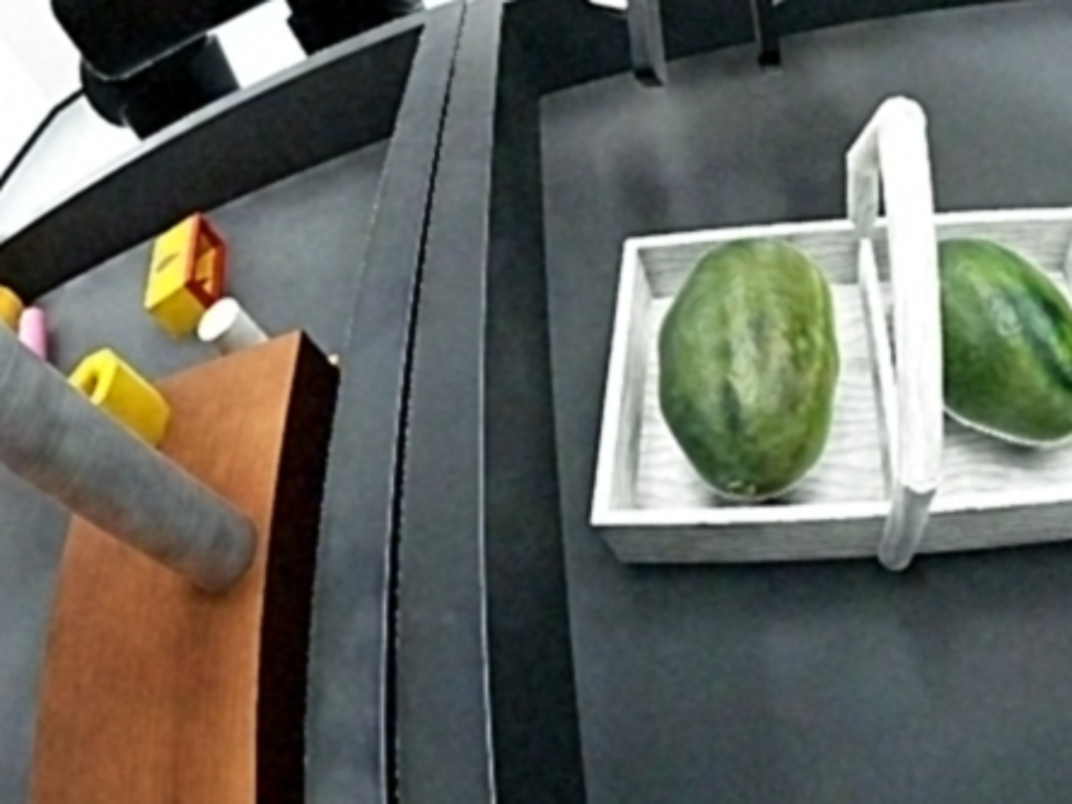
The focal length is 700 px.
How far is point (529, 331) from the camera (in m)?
0.266
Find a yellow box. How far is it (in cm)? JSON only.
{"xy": [177, 264], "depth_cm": 36.6}
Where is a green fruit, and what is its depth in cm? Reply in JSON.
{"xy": [776, 430], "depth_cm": 19.0}
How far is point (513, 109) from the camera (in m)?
0.328
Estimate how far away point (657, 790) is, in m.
0.184
